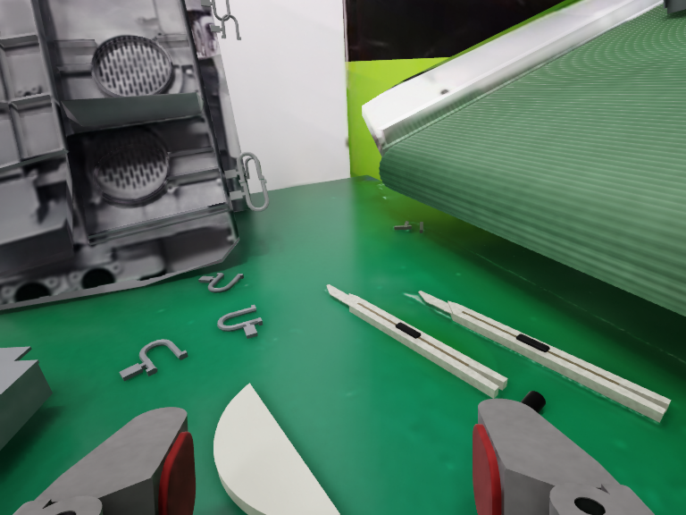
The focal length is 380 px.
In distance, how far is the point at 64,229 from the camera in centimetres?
31.8

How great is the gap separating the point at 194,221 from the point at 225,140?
0.714 feet

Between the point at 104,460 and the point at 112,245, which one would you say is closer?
the point at 104,460

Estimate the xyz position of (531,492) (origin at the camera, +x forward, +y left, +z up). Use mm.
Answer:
(99, -49, -61)

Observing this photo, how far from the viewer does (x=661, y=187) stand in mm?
236

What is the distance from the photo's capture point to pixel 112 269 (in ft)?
1.180

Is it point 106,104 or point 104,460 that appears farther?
point 106,104

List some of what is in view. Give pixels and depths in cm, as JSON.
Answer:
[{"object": "grey hook", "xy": [249, 333], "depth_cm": 28.3}, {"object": "utility knife", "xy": [656, 409], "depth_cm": 19.8}]

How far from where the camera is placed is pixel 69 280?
35.0cm

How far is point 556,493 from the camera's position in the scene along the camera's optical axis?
91mm

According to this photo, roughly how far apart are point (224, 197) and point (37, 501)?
323 millimetres

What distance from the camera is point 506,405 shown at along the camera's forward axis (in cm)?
13.9

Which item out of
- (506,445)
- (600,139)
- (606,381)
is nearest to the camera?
(506,445)

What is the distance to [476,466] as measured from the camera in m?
0.129

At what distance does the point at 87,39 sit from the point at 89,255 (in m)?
0.206

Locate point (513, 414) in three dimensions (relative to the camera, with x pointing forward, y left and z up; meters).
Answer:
(0.132, -0.059, -0.055)

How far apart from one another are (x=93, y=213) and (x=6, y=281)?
0.092 meters

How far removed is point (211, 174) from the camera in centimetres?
38.8
